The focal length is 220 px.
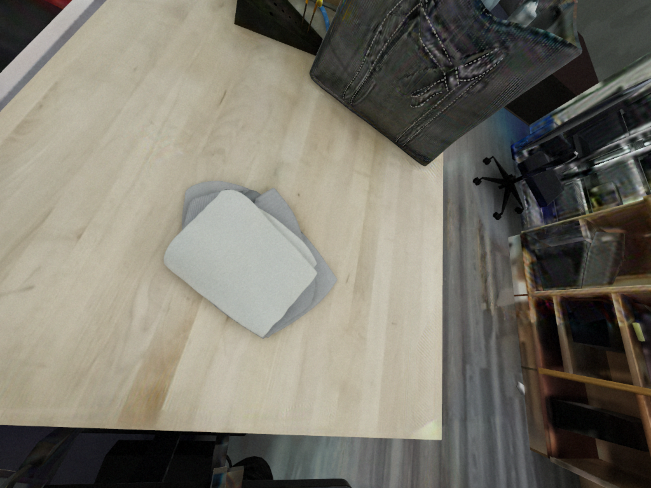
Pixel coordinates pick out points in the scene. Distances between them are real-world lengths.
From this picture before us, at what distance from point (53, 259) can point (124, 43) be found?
387 millimetres

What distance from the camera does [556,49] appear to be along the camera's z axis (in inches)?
13.35

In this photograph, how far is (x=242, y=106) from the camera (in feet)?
1.48

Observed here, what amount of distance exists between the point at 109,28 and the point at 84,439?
51.16 inches

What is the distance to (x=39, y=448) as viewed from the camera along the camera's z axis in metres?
0.25

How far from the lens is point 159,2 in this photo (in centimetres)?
43.9

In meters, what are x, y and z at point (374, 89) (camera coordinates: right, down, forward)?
(0.107, -0.339, 0.490)

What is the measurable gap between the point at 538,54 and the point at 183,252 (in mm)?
608

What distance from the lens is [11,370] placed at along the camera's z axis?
9.88 inches

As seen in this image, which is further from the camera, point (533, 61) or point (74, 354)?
point (533, 61)

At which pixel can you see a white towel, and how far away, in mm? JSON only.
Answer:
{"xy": [255, 276], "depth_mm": 330}

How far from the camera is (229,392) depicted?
0.32 metres

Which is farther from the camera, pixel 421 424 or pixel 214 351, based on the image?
pixel 421 424

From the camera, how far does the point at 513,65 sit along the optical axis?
364 mm

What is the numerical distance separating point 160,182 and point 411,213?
20.48 inches

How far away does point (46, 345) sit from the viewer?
0.872 ft

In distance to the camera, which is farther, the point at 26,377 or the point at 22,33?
the point at 22,33

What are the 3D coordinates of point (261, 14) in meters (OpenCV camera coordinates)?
(-0.140, -0.502, 0.490)
